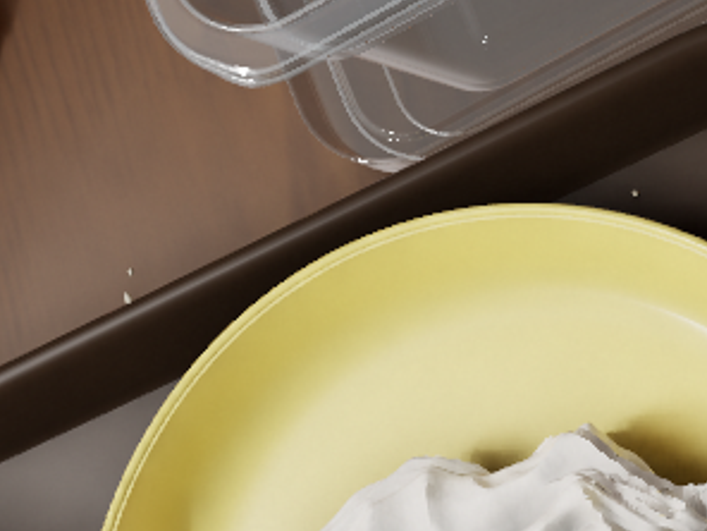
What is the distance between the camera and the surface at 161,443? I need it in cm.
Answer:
53.0 centimetres
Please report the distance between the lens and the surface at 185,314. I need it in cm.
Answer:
54.5 centimetres
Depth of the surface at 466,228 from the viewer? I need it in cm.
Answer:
51.1 centimetres
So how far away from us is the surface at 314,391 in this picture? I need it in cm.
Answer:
53.7 centimetres
